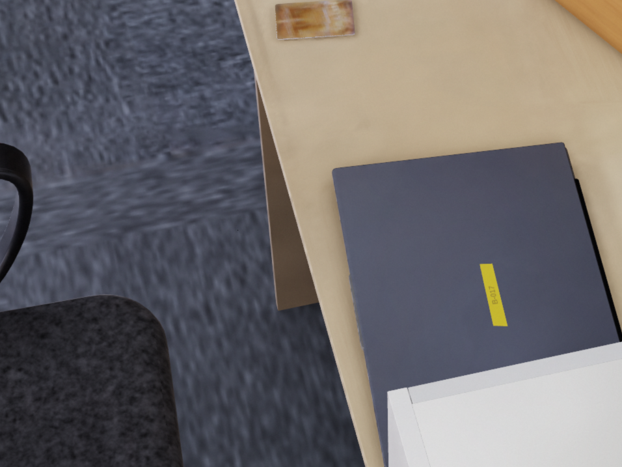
**Tell me which of the card near (319, 24) and the surface at (332, 410) is more distant from the lens.**
surface at (332, 410)

**Is it the case that the surface at (501, 109) lies farther from the camera than the surface at (198, 125)?**
no

**need distance the surface at (332, 410) to the surface at (198, 125)
Use feet. Round it. Leave out the unit.**
2

**How far is the surface at (22, 116) to the card near (319, 24)? Use feet. Round it. Leave out the unit.**
3

**Checking: how far is the surface at (58, 262) from my camera right now? Use feet. Round it. Leave out the unit.**
9

